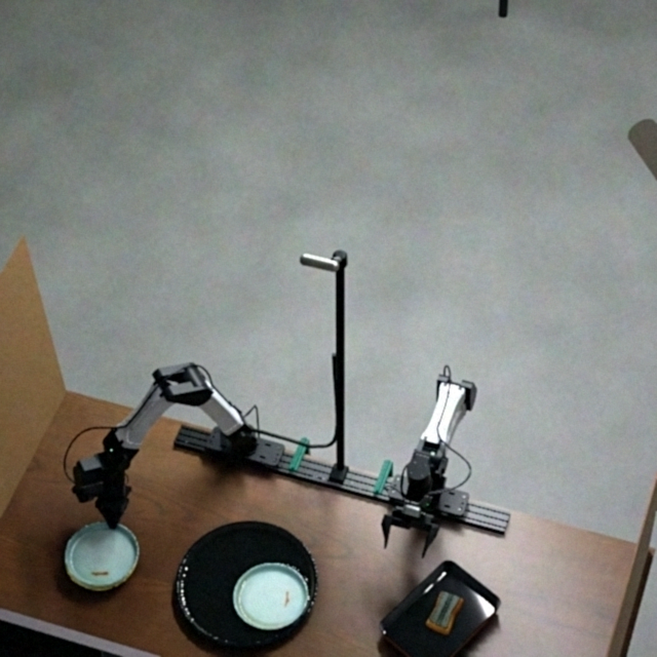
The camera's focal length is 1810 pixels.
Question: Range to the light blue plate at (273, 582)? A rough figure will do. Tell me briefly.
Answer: About 4.5 m.

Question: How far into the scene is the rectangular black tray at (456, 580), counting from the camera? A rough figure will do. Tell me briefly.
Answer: 4.5 m or so.

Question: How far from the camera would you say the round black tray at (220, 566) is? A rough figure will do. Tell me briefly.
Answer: Roughly 4.5 m from the viewpoint.

